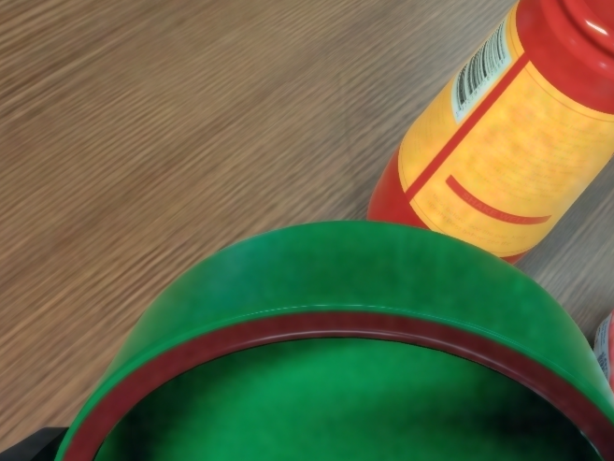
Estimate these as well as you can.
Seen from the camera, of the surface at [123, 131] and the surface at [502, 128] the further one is the surface at [123, 131].
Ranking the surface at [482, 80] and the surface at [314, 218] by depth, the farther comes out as the surface at [314, 218].
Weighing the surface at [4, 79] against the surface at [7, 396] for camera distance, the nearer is the surface at [7, 396].
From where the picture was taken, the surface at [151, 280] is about 10.3 in away.
